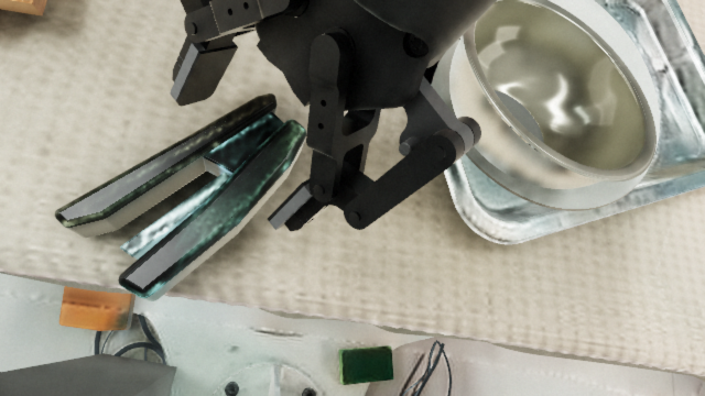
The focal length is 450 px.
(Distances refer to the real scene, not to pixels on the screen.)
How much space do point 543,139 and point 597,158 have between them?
37 millimetres

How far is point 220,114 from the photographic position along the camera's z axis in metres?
0.266

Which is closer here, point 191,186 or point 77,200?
point 77,200

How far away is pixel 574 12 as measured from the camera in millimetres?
341

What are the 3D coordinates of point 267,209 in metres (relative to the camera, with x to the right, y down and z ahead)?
(-0.049, 0.007, 0.258)

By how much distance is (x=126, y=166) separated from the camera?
0.245 meters

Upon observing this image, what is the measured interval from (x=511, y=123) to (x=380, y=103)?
9.3 cm

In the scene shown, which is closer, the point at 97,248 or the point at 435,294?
the point at 97,248

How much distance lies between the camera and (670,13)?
37.0 centimetres

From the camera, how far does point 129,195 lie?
212 millimetres

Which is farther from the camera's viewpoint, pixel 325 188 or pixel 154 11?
pixel 154 11

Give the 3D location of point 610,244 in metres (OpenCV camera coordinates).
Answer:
(0.180, 0.033, 0.312)

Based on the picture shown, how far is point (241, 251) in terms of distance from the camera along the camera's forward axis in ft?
0.812

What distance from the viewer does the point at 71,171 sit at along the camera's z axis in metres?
0.237

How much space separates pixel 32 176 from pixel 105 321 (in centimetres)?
69.2

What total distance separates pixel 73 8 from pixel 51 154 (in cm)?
9.2

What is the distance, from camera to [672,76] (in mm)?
370

